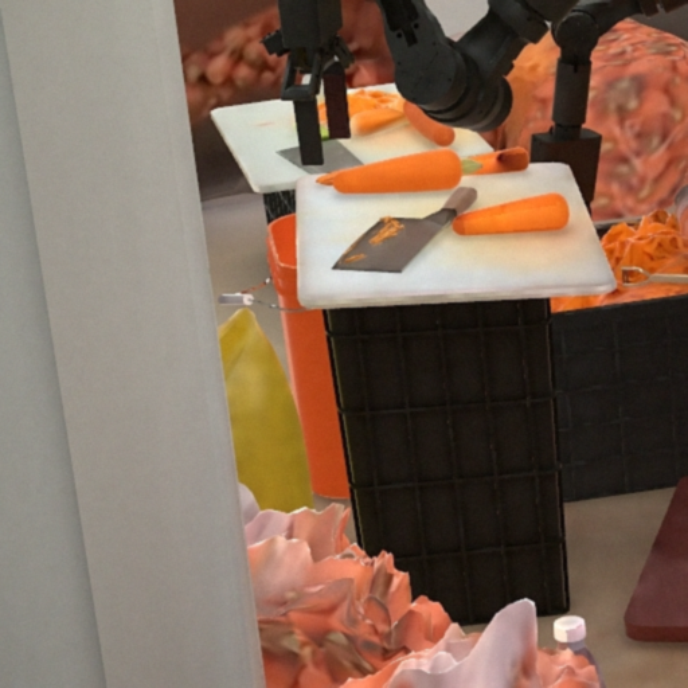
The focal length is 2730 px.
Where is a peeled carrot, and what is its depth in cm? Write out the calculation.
Pixel: (539, 214)
Endpoints: (454, 231), (568, 208)
Apparent span = sqrt((568 - 454)**2 + (231 - 208)**2) = 116 px
Actual span ~ 13.9 cm
Distance = focal length * actual span / apparent span = 2730 * 13.9 / 116 = 327.1 cm
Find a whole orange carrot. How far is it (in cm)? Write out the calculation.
Pixel: (398, 179)
Endpoints: (333, 187), (480, 163)
Apparent span = sqrt((480 - 333)**2 + (187 - 163)**2) = 149 px
Actual span ~ 19.1 cm
Distance = focal length * actual span / apparent span = 2730 * 19.1 / 149 = 350.0 cm
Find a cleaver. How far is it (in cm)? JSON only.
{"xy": [376, 247], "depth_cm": 323.7}
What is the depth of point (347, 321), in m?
3.166
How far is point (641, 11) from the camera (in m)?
3.659
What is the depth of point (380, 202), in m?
3.450
